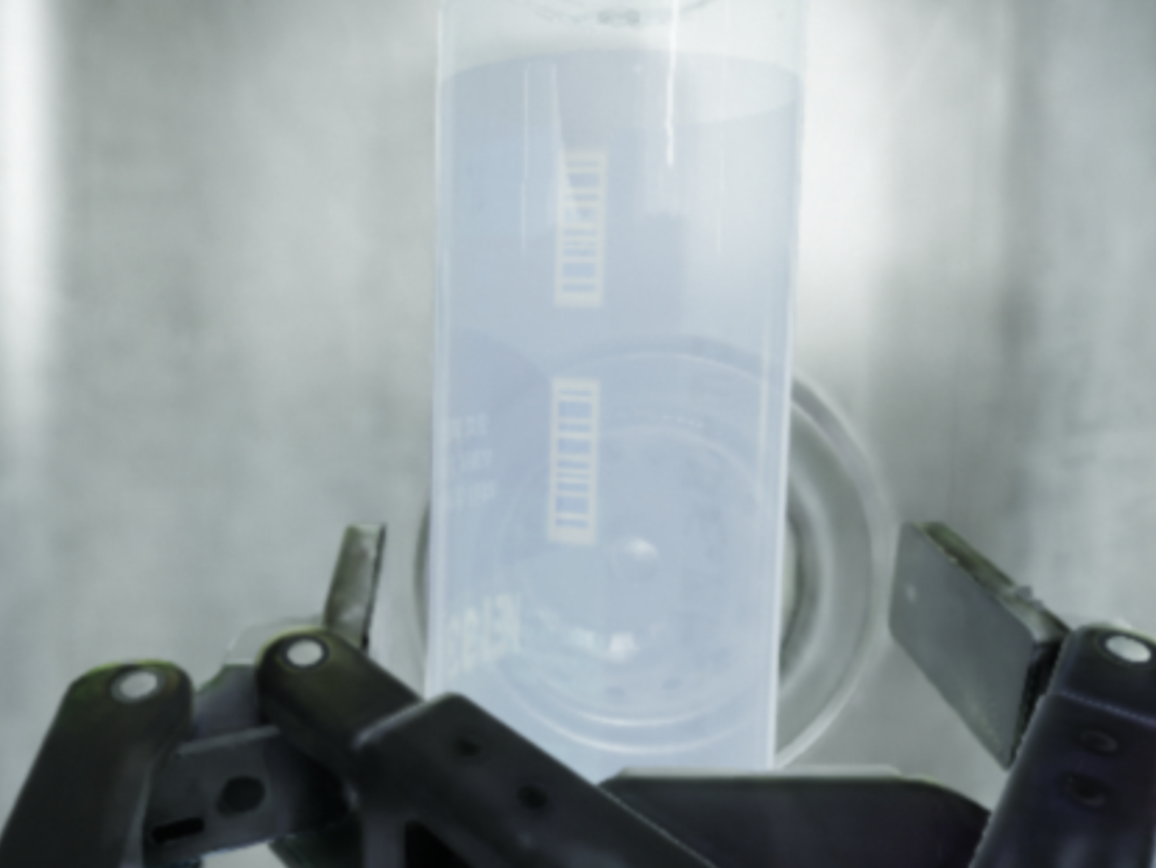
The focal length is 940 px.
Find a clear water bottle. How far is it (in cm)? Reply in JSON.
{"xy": [557, 182], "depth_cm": 15.7}
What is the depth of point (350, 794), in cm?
11.6
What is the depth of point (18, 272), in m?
0.216
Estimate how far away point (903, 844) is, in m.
0.087
